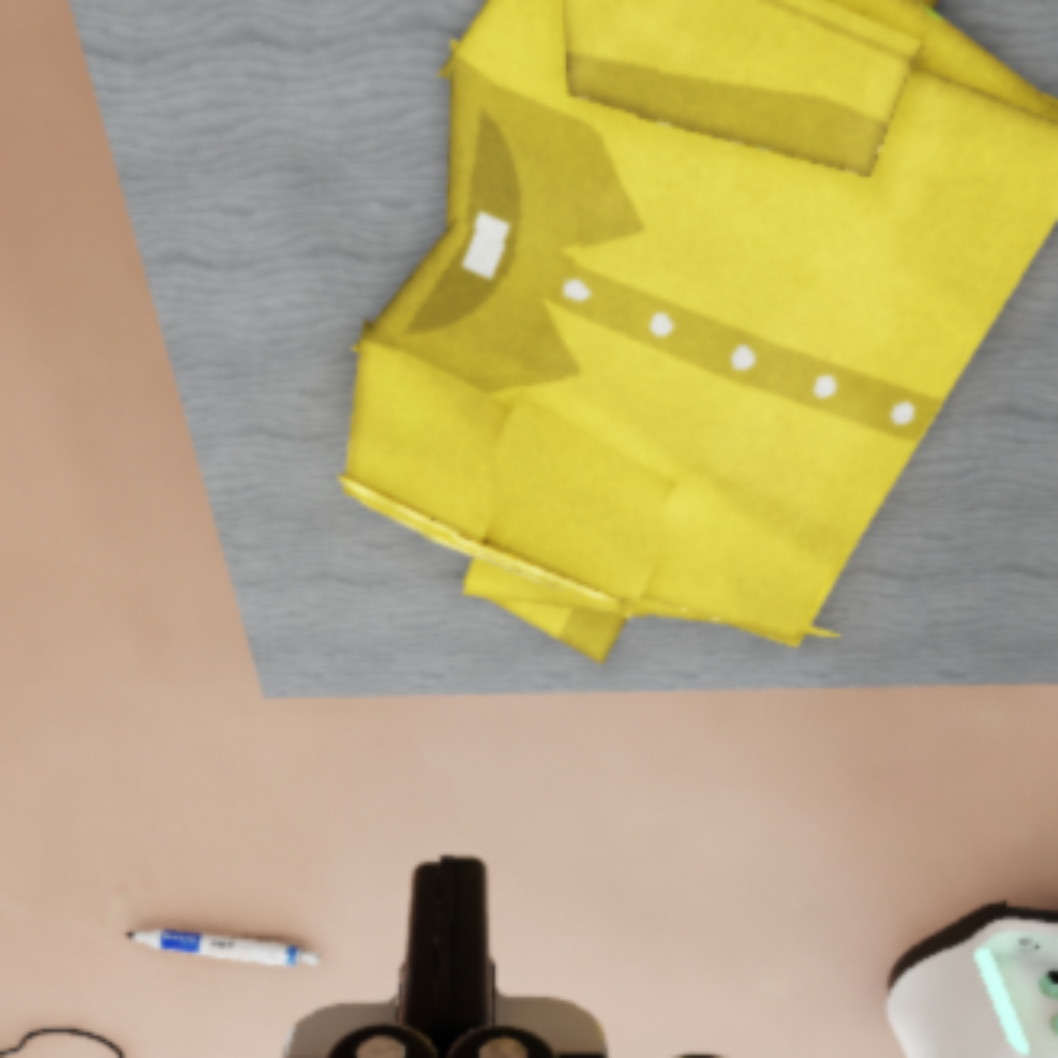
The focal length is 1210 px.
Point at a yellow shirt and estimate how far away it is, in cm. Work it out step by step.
Location: (567, 371)
Endpoints: (440, 70), (949, 388)
Apparent size = sqrt((949 - 440)**2 + (388 - 70)**2) = 600 px
Physical size ~ 23.5 cm
Distance = focal length * physical size / apparent size = 1210 * 23.5 / 600 = 47.4 cm
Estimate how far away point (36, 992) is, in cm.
100.2
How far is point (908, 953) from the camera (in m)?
0.86
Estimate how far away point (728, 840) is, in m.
0.81
